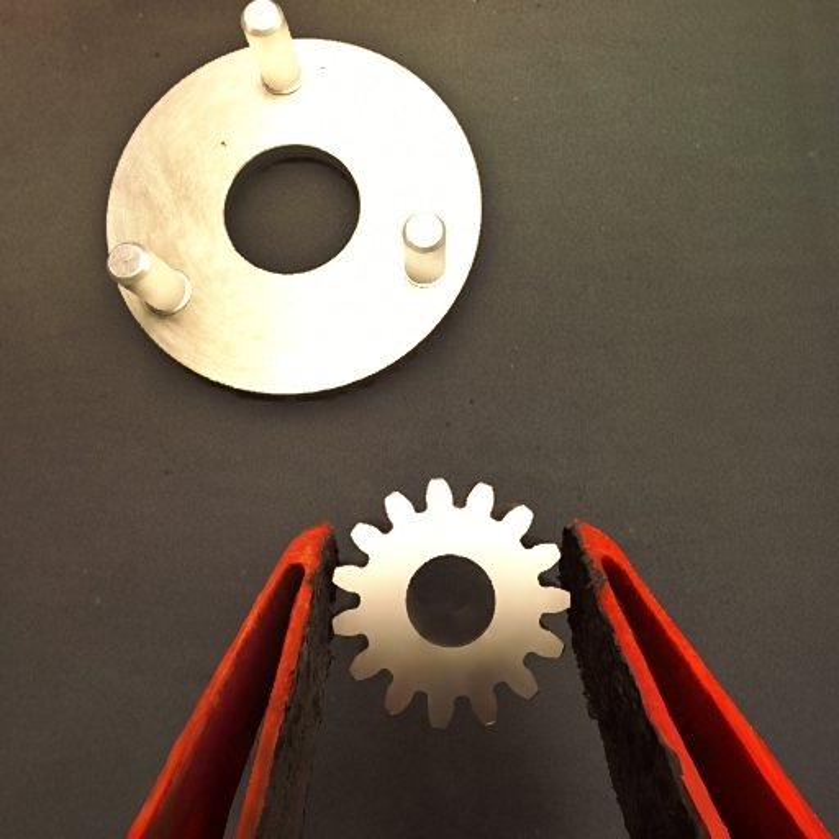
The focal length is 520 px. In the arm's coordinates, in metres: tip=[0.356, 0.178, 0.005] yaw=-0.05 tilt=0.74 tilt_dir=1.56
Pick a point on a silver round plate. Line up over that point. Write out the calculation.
Silver round plate: pixel (394, 146)
Where the gripper would land: (443, 531)
Error right in the picture ≈ -0.017 m
Error up in the picture ≈ 0.139 m
Picture right, in the arm's axes = (cos(yaw), sin(yaw)) = (cos(-0.05), sin(-0.05)) = (0.999, -0.050)
Picture up, in the arm's axes = (-sin(yaw), cos(yaw)) = (0.050, 0.999)
Move = error right × picture right + error up × picture up = -0.017 × (0.999, -0.050) + 0.139 × (0.050, 0.999) = (-0.010, 0.140) m
Target = tip + move = (0.356, 0.178) + (-0.010, 0.140) = (0.346, 0.318) m
Length of the move = √((-0.010)² + 0.140²) = 0.140 m
Lined up before moving (within 0.02 m)? 0.140 ≥ 0.02, so no
